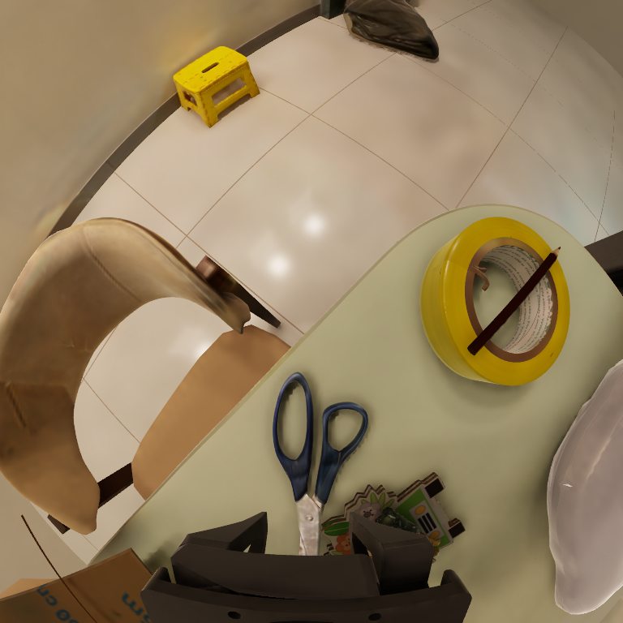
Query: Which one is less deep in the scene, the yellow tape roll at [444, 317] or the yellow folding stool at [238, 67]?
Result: yellow tape roll
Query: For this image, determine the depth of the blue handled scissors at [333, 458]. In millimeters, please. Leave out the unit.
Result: 195
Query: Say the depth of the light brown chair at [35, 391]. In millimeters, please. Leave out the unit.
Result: 330
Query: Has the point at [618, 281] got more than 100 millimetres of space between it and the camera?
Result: yep
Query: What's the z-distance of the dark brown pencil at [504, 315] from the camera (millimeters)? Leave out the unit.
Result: 166
